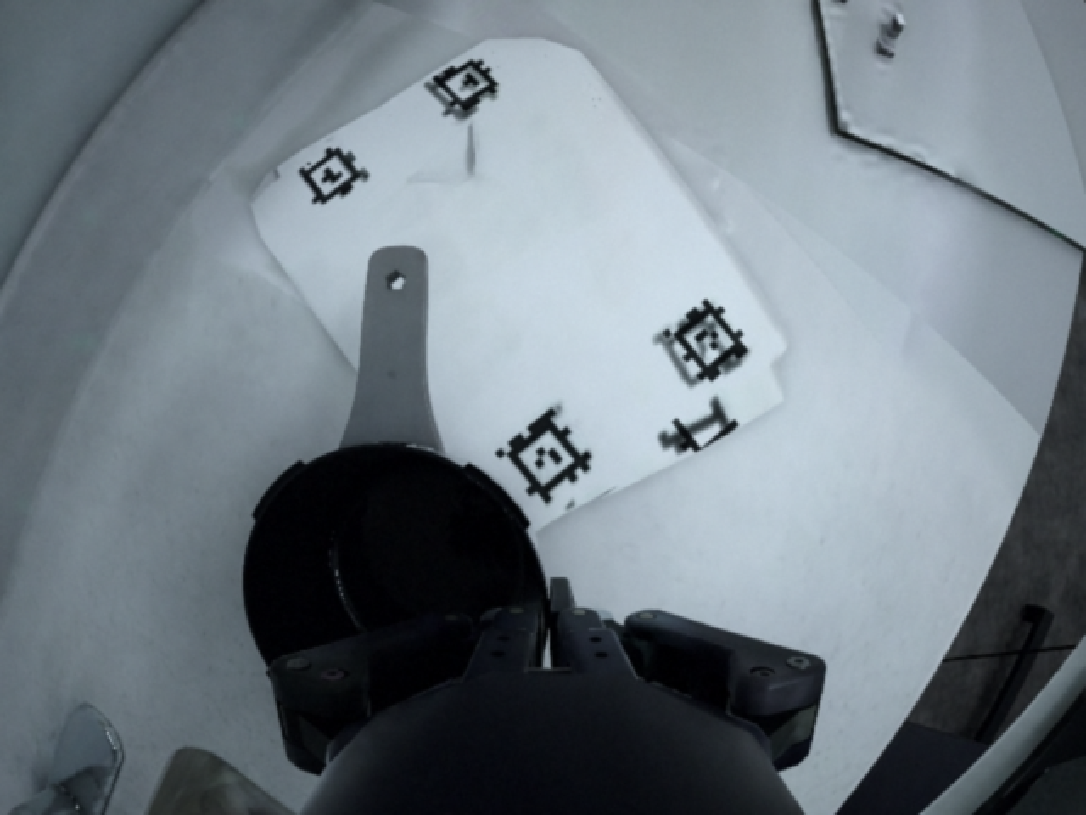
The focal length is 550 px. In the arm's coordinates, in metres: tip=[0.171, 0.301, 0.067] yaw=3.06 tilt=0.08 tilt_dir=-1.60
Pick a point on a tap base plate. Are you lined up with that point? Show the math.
Tap base plate: pixel (97, 741)
Going straight down, the gripper lands at: (546, 556)
Error right in the image ≈ -0.343 m
Error up in the image ≈ -0.176 m
Image right, in the arm's axes = (cos(yaw), sin(yaw)) = (cos(3.06), sin(3.06)) = (-0.997, 0.082)
Image up, in the arm's axes = (-sin(yaw), cos(yaw)) = (-0.082, -0.997)
Move = error right × image right + error up × image up = -0.343 × (-0.997, 0.082) + (-0.176) × (-0.082, -0.997) = (0.356, 0.147) m
Goal = tip + move = (0.171, 0.301) + (0.356, 0.147) = (0.527, 0.448) m
Distance to move = √(0.356² + 0.147²) = 0.385 m
Lined up (within 0.02 m)? 0.385 ≥ 0.02, so no
